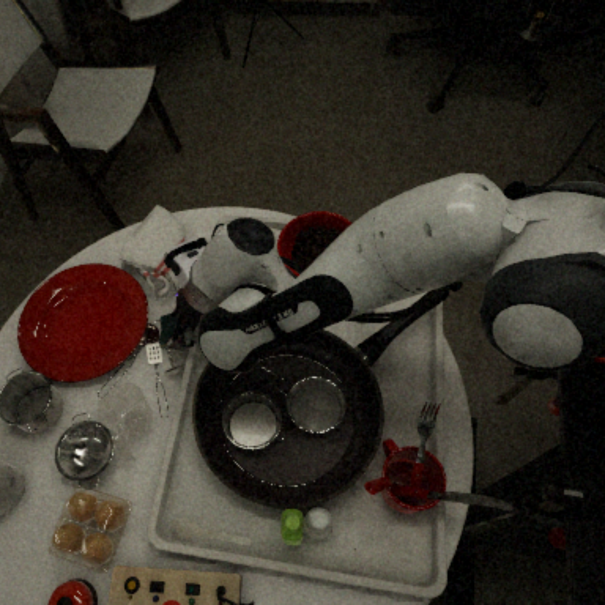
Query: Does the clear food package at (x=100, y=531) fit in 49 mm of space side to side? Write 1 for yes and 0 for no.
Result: 0
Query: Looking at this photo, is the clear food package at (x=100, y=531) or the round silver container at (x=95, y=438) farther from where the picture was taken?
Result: It would be the round silver container.
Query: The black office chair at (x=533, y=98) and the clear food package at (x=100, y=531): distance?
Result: Somewhere around 2296 mm.
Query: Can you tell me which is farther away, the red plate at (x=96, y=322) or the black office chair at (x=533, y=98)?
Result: The black office chair, it's more distant.
